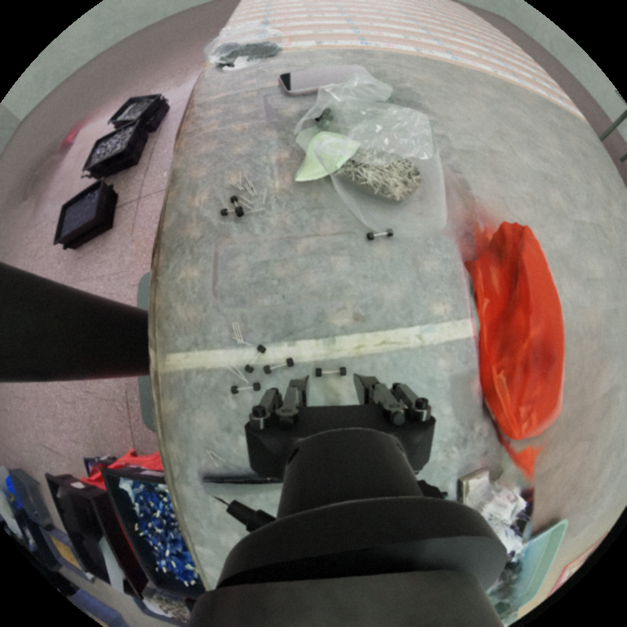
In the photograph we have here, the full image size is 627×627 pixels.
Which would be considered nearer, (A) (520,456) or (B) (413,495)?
(B) (413,495)

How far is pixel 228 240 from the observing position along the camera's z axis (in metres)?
0.279

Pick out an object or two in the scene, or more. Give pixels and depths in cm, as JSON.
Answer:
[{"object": "clear bag", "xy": [378, 157], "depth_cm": 18.4}, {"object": "red plastic bag", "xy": [522, 364], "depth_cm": 20.1}]

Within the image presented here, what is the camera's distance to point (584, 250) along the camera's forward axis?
0.878 feet

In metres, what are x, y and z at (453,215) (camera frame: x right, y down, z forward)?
(0.175, -0.123, 0.278)

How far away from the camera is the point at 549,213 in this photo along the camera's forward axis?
0.913ft

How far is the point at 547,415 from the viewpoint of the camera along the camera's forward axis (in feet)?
0.622

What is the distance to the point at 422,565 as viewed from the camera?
0.027 meters

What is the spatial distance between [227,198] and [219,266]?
3.60 inches

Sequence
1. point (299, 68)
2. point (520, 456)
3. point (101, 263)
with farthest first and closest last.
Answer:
point (101, 263), point (299, 68), point (520, 456)

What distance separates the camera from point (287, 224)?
0.920ft

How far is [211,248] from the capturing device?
0.912 ft

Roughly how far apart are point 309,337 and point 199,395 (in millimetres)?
135

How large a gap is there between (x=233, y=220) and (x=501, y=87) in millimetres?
707

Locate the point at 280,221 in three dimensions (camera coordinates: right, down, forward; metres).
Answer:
(-0.038, -0.104, 0.281)

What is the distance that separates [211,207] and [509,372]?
15.36 inches

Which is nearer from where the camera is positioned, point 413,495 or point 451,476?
point 413,495

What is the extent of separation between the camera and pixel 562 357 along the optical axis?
18.5cm
